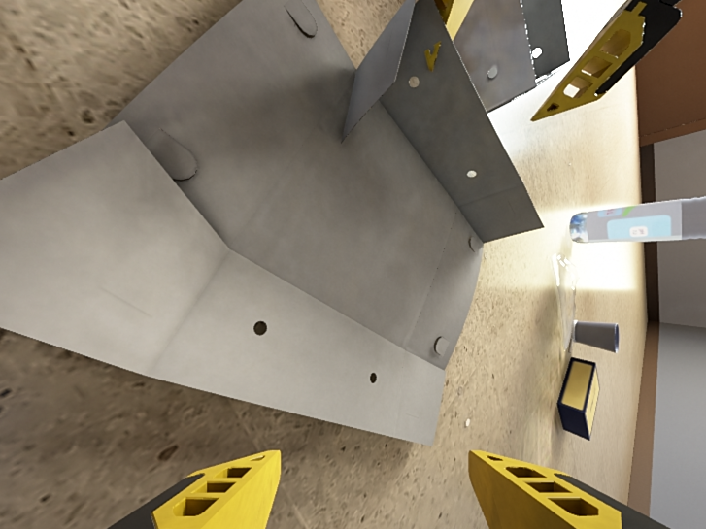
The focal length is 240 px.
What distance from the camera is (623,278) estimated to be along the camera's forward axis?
4.373 feet

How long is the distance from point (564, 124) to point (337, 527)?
95.1 cm

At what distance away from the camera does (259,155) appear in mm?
164

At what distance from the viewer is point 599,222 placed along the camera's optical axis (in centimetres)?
59.2

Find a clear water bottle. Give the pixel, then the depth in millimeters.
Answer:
(588,226), 609 millimeters

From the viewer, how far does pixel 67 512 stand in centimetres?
11.9

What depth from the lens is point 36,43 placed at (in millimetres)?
113

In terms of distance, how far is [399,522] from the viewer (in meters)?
0.25

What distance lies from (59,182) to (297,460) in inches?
8.49

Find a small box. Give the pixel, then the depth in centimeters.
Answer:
[577,405], 55.0 centimeters

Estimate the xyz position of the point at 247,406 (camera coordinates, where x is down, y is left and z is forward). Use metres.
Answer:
(0.098, 0.073, 0.166)

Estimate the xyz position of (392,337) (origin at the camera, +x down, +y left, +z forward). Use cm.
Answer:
(7.5, -4.1, 24.5)

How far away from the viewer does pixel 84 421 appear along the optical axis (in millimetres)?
122

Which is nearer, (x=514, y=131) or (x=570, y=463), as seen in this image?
(x=514, y=131)

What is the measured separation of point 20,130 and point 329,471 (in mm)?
286

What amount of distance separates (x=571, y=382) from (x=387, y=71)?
0.81 meters

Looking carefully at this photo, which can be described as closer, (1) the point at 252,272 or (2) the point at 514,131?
(1) the point at 252,272

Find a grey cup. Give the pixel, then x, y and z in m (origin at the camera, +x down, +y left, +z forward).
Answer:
(586, 329), at (0.175, -0.628, 0.627)

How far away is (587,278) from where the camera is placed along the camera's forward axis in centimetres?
77.9

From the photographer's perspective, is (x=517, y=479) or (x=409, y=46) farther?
(x=409, y=46)
